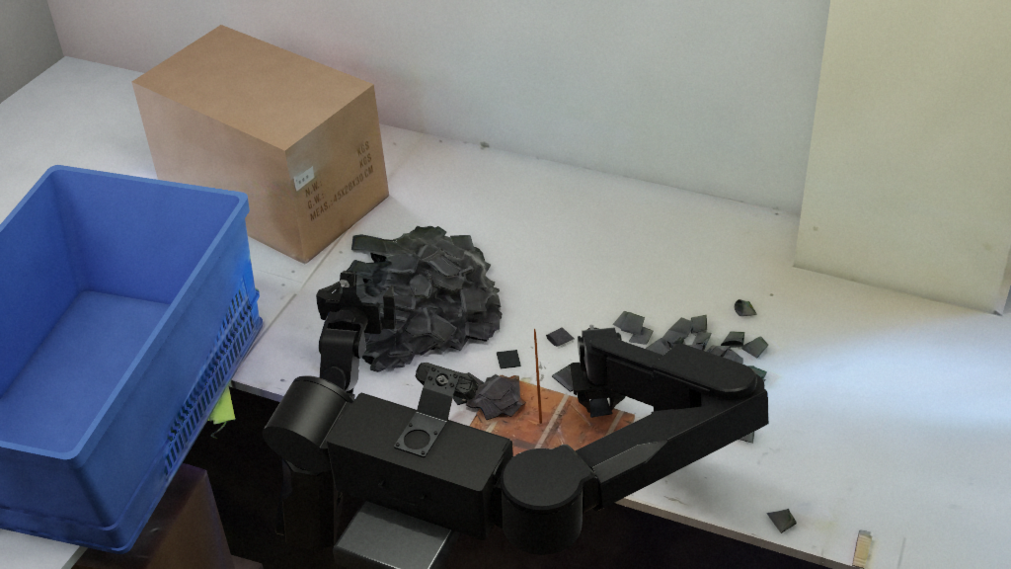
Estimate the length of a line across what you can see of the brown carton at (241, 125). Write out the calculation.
True span ≈ 58.7 cm
Edges: (141, 75), (386, 198)
Span in pixels = √((386 - 141)² + (198 - 75)²) = 274 px
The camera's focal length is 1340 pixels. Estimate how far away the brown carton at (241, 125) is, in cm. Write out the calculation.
Distance = focal length · true span / span in pixels = 1340 · 58.7 / 274 = 287.1 cm
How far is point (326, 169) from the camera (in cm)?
280.3
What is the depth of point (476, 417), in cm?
251.0
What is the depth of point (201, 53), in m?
2.94
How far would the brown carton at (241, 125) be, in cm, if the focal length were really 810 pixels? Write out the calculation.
Distance = focal length · true span / span in pixels = 810 · 58.7 / 274 = 173.5 cm
